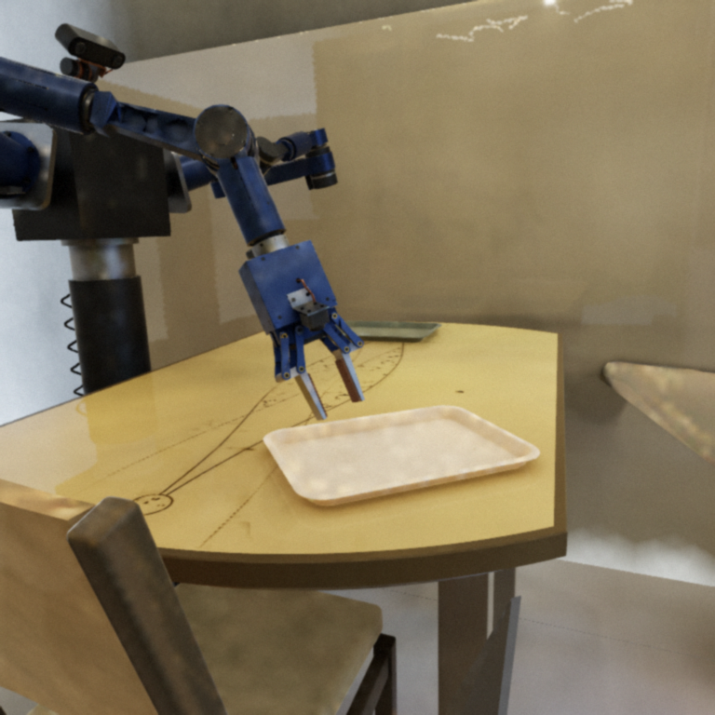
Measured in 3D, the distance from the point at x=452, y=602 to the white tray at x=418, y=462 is 9.0 inches.
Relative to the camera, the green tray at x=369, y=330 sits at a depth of 64.7 inches.
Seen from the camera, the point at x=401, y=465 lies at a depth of 27.8 inches.
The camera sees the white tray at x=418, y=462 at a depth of 28.0 inches.
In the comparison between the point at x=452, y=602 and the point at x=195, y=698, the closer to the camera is the point at x=195, y=698.
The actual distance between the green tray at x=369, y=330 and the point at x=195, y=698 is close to 50.3 inches.
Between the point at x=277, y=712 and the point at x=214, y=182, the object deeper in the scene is the point at x=214, y=182.
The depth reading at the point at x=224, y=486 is 26.2 inches.
